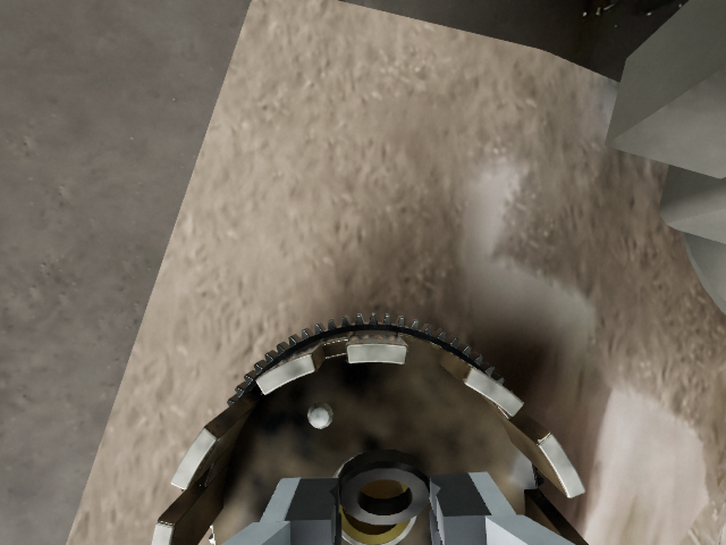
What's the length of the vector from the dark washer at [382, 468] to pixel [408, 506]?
~1.6 centimetres.
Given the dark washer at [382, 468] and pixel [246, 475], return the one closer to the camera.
The dark washer at [382, 468].
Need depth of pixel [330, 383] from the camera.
~10.0 centimetres.
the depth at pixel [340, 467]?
~9.7 centimetres.
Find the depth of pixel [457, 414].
~9.9 centimetres.
